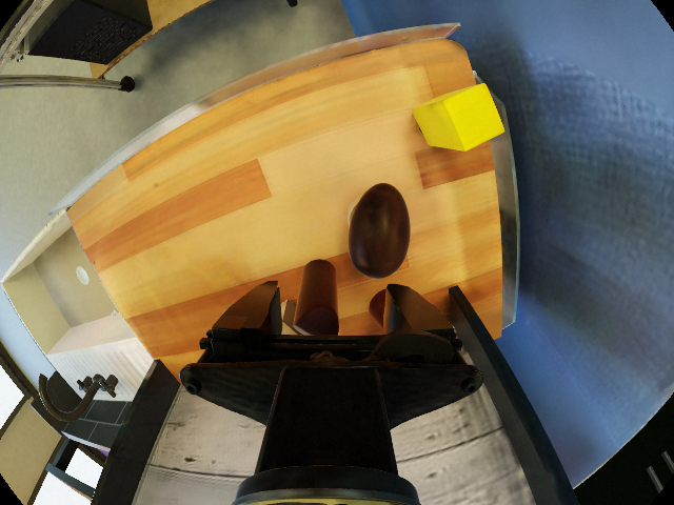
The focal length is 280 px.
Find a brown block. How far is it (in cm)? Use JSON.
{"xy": [311, 304], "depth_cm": 16.0}
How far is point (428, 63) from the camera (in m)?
0.157
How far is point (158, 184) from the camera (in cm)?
18.7
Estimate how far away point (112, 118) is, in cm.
59.9
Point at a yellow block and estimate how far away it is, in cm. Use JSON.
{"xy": [481, 121], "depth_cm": 12.1}
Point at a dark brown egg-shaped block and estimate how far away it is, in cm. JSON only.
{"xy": [381, 215], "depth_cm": 15.5}
